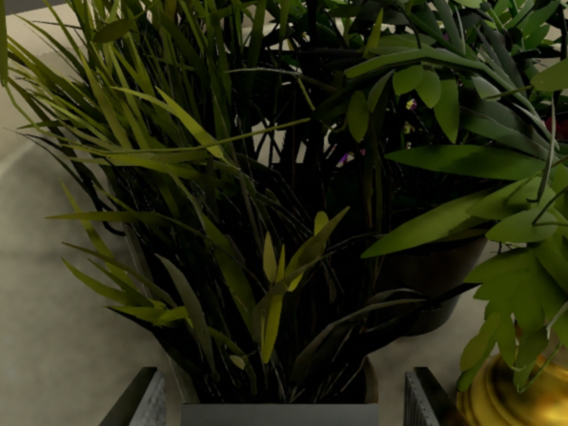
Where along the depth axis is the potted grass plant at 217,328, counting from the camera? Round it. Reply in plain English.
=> That's 20 centimeters.
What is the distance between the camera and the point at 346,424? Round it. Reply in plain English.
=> I'd estimate 8 centimeters.
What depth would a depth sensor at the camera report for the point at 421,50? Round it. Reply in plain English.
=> Looks like 12 centimeters.
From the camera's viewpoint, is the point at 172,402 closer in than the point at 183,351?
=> No.
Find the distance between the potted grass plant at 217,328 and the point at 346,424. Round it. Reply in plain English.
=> approx 12 centimeters
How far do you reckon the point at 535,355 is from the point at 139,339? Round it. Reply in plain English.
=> My estimate is 25 centimeters.
